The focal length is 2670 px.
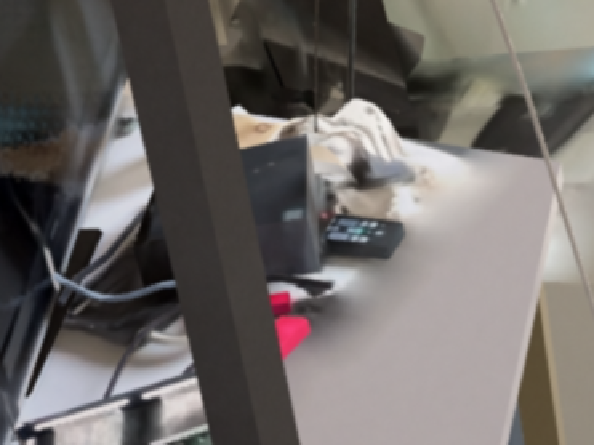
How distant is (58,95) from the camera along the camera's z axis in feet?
9.361

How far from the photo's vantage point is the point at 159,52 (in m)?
2.031

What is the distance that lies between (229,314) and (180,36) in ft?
0.838

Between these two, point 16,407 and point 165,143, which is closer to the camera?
point 165,143

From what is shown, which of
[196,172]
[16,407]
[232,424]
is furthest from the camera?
[16,407]

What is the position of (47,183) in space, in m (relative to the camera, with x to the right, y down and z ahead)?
(-0.262, -0.041, 2.802)

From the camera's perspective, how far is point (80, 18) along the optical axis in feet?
9.632

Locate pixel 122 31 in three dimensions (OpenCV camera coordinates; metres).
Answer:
(-0.133, -0.146, 2.040)

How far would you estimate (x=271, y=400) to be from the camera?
2228 millimetres

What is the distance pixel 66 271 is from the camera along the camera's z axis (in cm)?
289.4

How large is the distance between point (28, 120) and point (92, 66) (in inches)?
8.26

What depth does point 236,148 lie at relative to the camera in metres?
2.116

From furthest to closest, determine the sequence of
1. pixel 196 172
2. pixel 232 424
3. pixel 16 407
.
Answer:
pixel 16 407, pixel 232 424, pixel 196 172

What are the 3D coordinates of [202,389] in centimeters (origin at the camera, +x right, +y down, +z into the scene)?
(-7.9, 14.0, 222.6)

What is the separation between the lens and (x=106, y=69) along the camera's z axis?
3.000 metres

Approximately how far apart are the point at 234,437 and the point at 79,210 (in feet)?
2.292

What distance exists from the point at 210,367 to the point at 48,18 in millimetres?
748

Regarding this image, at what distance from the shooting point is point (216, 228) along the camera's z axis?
6.929 feet

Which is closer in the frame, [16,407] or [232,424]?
[232,424]

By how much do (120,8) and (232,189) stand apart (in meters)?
0.185

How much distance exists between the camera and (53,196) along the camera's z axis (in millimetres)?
2817

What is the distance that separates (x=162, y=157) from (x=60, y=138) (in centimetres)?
76.8
